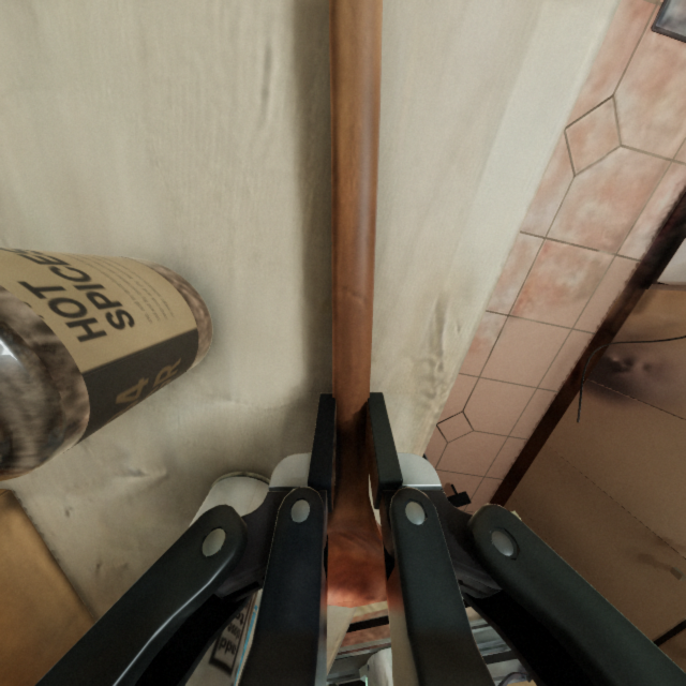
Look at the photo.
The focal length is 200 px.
the surface at [61, 447] depth estimate:
5.0 cm.
the surface at [30, 50] depth estimate:
7.1 cm.
the surface at [53, 162] depth estimate:
8.2 cm.
the surface at [522, 334] depth estimate:
107.6 cm.
the surface at [40, 115] depth estimate:
7.7 cm.
the surface at [596, 167] depth estimate:
83.8 cm.
dist the surface at [53, 162] to the surface at [61, 447]:
11.4 cm.
the surface at [162, 287] depth (from camera):
7.7 cm.
